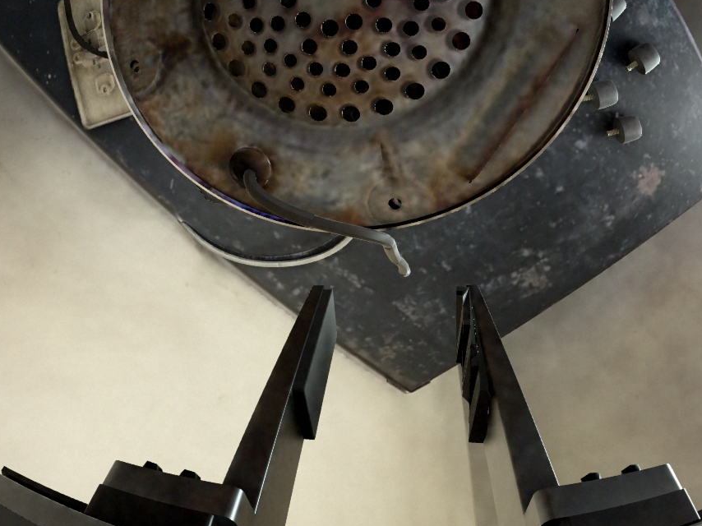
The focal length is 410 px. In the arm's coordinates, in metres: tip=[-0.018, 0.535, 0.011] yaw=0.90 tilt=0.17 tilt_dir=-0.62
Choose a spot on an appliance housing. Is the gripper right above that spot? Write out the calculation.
Appliance housing: pixel (587, 80)
Going straight down, the gripper lands at: (395, 249)
Offset right in the image ≈ 0.065 m
Offset up in the image ≈ 0.073 m
Image right, in the arm's axes = (cos(yaw), sin(yaw)) = (cos(0.90), sin(0.90)) = (0.622, 0.783)
Image up, in the arm's axes = (-sin(yaw), cos(yaw)) = (-0.783, 0.622)
Move = offset right * image right + offset up * image up = 0.065 * (0.622, 0.783) + 0.073 * (-0.783, 0.622) = (-0.017, 0.096) m
Goal = tip + move = (-0.018, 0.535) + (-0.017, 0.096) = (-0.035, 0.631) m
Length of the move = sqrt((-0.017)^2 + 0.096^2) = 0.097 m
Lined up (within 0.02 m)? 0.097 >= 0.02, so no
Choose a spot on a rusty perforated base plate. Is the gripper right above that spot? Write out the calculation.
Rusty perforated base plate: pixel (445, 126)
Going straight down, the gripper lands at: (395, 249)
Offset right in the image ≈ 0.017 m
Offset up in the image ≈ 0.053 m
Image right, in the arm's axes = (cos(yaw), sin(yaw)) = (cos(0.90), sin(0.90)) = (0.622, 0.783)
Image up, in the arm's axes = (-sin(yaw), cos(yaw)) = (-0.783, 0.622)
Move = offset right * image right + offset up * image up = 0.017 * (0.622, 0.783) + 0.053 * (-0.783, 0.622) = (-0.031, 0.046) m
Goal = tip + move = (-0.018, 0.535) + (-0.031, 0.046) = (-0.049, 0.581) m
Length of the move = sqrt((-0.031)^2 + 0.046^2) = 0.055 m
Lined up (within 0.02 m)? 0.055 >= 0.02, so no
